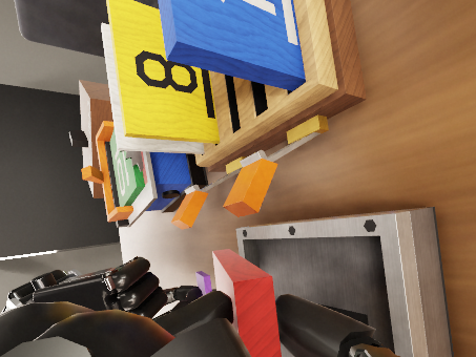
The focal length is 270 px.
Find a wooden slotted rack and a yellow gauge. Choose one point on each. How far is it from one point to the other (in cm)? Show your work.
Wooden slotted rack: pixel (257, 124), depth ≈ 20.5 cm
Yellow gauge: pixel (187, 114), depth ≈ 23.8 cm
Gap in the image plane ≈ 6.4 cm
Depth gap = 23.8 - 20.5 = 3.3 cm
Total distance = √(gap in the image plane² + depth gap²) = √(6.4² + 3.3²) = 7.2 cm
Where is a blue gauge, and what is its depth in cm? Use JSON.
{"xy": [242, 23], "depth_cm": 14.2}
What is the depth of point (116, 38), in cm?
21.0
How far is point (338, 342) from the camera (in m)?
0.075
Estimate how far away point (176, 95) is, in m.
0.234
